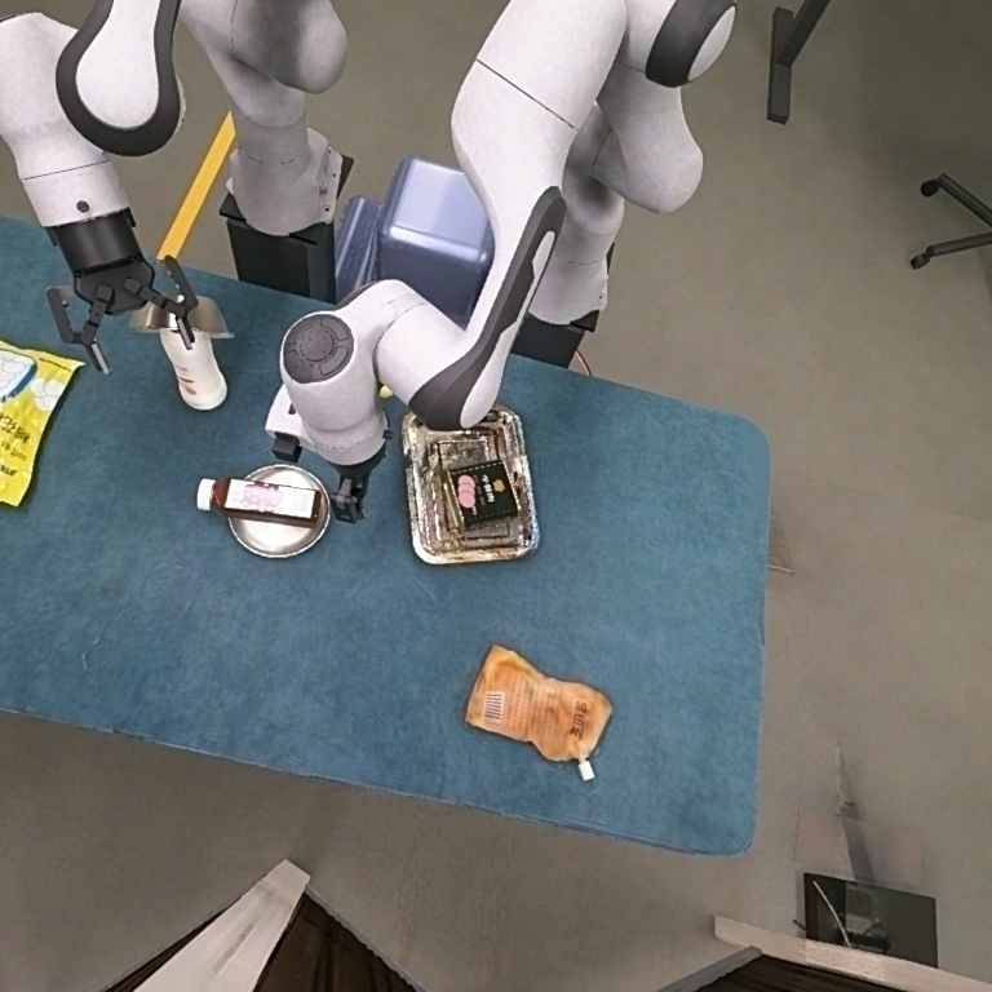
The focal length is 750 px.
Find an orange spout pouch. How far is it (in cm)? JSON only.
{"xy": [512, 691], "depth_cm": 103.3}
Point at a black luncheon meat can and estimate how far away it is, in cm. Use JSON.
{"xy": [483, 488], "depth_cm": 110.4}
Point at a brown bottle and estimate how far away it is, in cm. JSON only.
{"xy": [271, 496], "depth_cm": 104.4}
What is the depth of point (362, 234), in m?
1.733
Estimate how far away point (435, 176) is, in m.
1.347
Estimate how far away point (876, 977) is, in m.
1.114
